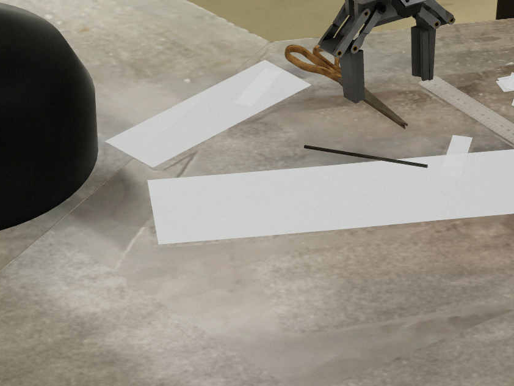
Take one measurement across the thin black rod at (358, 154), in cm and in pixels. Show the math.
Physical size ~ 13.5 cm
Edge pixels: (304, 146), (427, 166)
Apparent size = sqrt((427 - 304)**2 + (166 - 146)**2) = 125 px
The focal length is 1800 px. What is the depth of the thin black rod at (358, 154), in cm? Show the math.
Distance from the camera = focal length * physical size / apparent size = 1800 * 13.5 / 125 = 194.4 cm
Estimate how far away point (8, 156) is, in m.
1.756
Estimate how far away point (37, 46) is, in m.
1.845
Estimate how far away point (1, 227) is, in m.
1.787
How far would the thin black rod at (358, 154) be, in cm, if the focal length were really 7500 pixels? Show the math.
Distance from the camera = focal length * physical size / apparent size = 7500 * 13.5 / 125 = 810.0 cm
